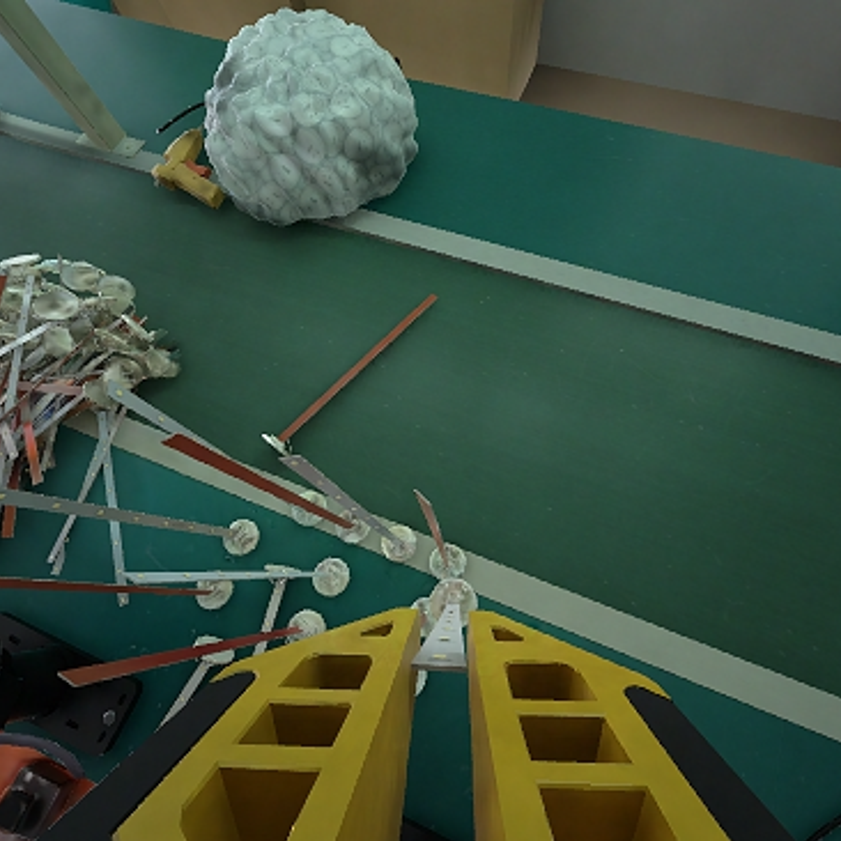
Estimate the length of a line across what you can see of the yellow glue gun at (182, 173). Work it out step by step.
Real span ≈ 8.2 cm
Opposite edges: (154, 182), (205, 167)
Span in the image = √((205 − 154)² + (182 − 167)²) = 53 px
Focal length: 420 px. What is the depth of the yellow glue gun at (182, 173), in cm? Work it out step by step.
Depth = focal length × real span ÷ span in the image = 420 × 8.2 ÷ 53 = 65.0 cm
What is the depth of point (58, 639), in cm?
45.7
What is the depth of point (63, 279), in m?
0.54
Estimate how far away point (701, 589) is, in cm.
45.7
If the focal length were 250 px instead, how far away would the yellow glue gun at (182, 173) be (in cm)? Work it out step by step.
Depth = focal length × real span ÷ span in the image = 250 × 8.2 ÷ 53 = 38.7 cm
